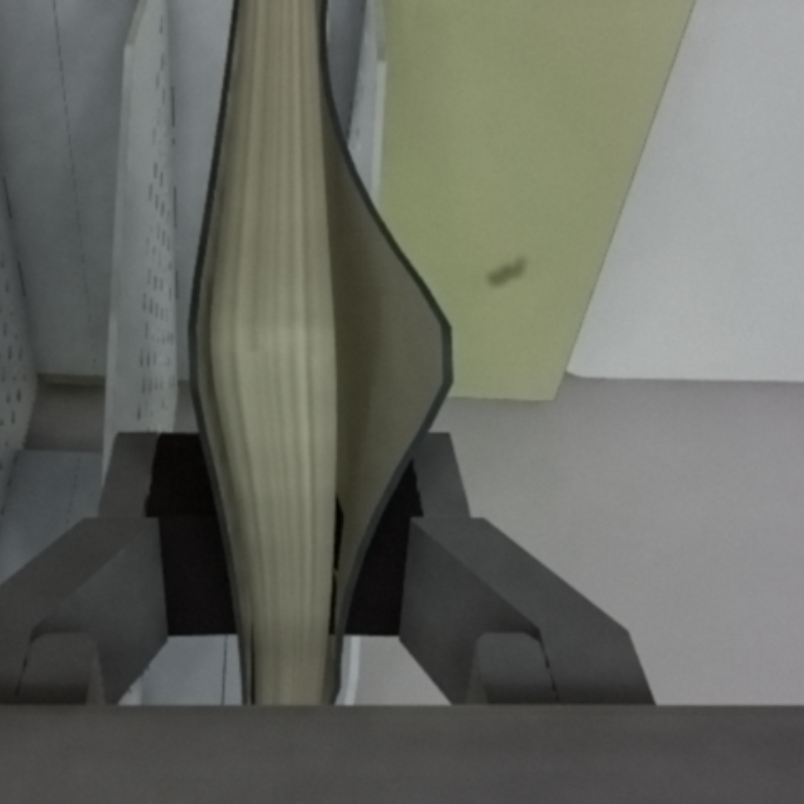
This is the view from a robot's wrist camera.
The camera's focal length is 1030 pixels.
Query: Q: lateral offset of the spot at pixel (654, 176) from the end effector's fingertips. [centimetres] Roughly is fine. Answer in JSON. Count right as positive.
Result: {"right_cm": 19}
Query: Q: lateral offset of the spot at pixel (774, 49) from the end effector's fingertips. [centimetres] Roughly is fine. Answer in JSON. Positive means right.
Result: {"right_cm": 22}
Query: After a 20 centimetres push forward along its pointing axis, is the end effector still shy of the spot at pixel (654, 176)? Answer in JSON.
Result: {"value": true}
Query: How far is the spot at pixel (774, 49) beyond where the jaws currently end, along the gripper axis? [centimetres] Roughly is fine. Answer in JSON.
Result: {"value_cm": 36}
